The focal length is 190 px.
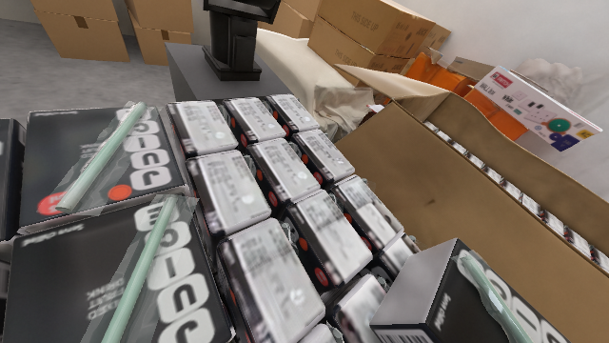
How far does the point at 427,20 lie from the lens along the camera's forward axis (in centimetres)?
72.1

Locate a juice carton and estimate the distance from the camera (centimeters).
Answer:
(267, 272), 8.4 centimeters

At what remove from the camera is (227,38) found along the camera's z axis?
0.232 meters

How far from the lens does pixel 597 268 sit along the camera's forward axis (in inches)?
6.38

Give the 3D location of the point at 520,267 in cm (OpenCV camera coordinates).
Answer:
(19.4, 8.6, 17.0)

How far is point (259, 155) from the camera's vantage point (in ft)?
0.406

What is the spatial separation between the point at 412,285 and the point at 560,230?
1.504ft

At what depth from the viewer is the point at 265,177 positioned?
0.115 meters

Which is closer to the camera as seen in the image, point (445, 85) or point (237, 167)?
point (237, 167)

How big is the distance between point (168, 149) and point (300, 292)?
0.306 feet

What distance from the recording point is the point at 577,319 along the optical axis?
0.153 metres

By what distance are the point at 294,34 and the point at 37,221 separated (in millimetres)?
1392

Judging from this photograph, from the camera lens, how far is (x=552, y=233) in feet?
0.576

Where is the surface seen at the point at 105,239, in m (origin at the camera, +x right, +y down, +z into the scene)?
(-0.069, 0.024, 0.066)

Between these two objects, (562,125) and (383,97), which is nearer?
(562,125)

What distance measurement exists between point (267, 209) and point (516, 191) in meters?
0.496

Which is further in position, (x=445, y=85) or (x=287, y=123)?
(x=445, y=85)

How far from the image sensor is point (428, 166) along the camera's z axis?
21.3cm
